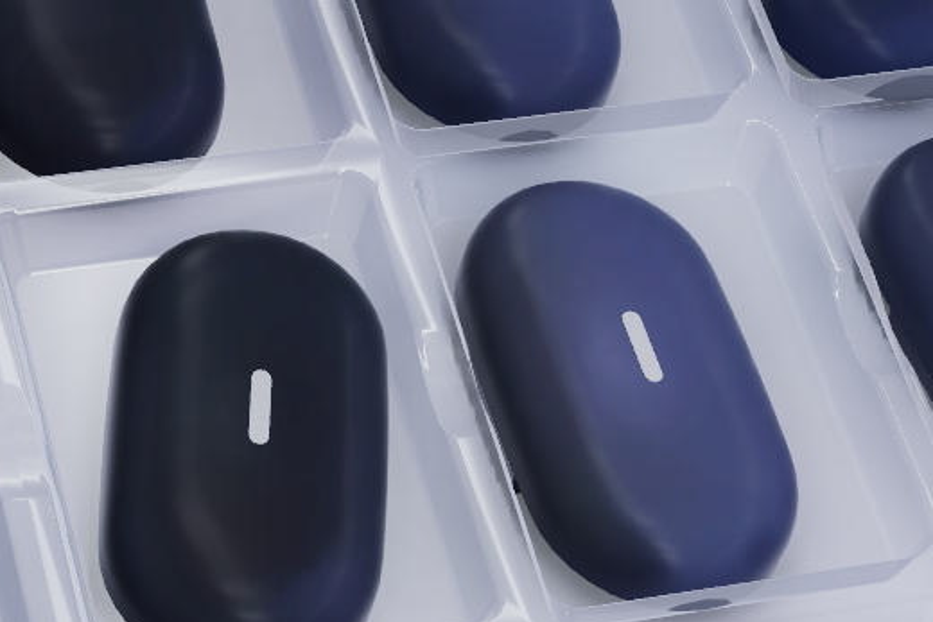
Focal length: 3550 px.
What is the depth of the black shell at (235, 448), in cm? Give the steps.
Real size: about 4.6 cm
Endpoints: (102, 444), (389, 454)
Size in the image = sqrt((389 - 102)^2 + (454 - 444)^2) = 287 px
Distance from the camera = focal length * real size / size in the image = 3550 * 4.6 / 287 = 56.9 cm
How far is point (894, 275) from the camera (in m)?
0.598
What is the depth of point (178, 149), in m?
0.605
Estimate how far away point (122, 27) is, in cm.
61.0
